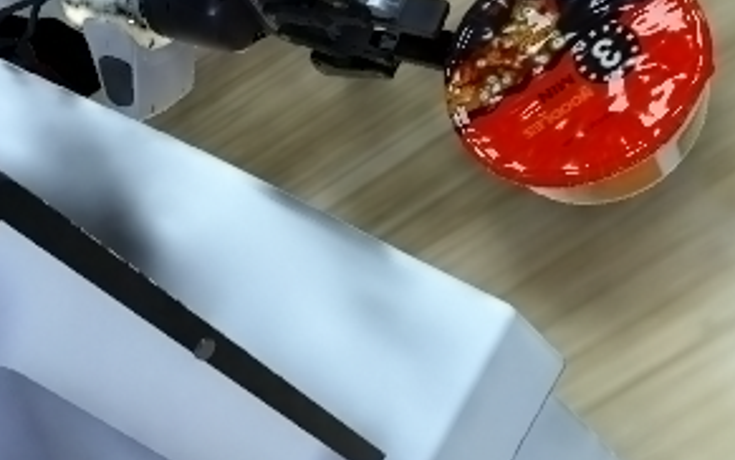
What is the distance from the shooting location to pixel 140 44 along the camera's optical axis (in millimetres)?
1010

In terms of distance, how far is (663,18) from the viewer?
90.7 centimetres

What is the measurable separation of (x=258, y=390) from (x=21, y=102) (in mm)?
260

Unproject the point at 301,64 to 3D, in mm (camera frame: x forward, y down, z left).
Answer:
(1073, -101, 40)

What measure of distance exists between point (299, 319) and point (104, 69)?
0.42 meters

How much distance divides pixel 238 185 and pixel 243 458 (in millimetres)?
165

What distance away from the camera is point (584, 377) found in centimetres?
93.1

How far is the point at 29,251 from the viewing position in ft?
1.34

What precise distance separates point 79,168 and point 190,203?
0.06 meters

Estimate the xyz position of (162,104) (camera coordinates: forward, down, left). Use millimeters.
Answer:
(1048, -75, 122)

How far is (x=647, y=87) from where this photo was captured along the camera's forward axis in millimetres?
895

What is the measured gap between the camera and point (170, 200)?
0.68m

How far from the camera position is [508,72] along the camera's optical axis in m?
0.93

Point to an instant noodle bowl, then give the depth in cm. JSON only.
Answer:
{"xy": [564, 44], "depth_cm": 92.3}

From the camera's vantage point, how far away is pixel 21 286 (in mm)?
413
